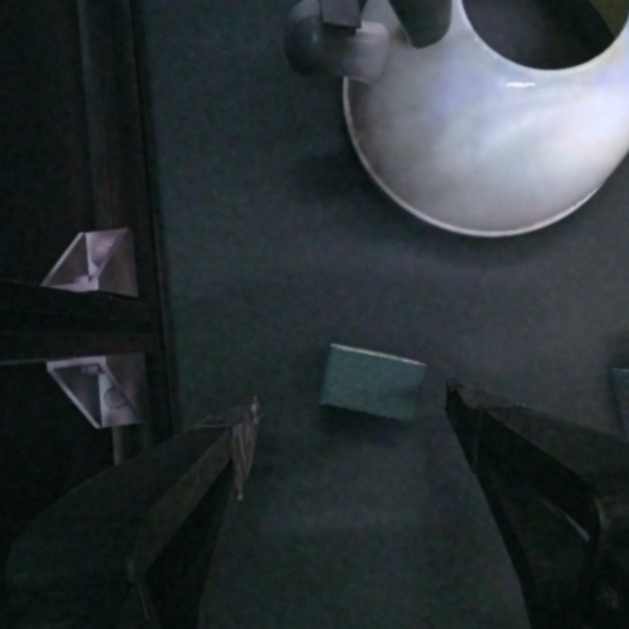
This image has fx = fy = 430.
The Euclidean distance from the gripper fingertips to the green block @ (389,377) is 0.6 inches.
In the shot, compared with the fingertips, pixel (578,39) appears higher.
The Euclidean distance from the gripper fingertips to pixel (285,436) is 2.2 inches.
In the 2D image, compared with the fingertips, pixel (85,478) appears lower.
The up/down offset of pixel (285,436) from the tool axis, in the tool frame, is 1.6 inches down.
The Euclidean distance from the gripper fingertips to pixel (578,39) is 7.5 inches.
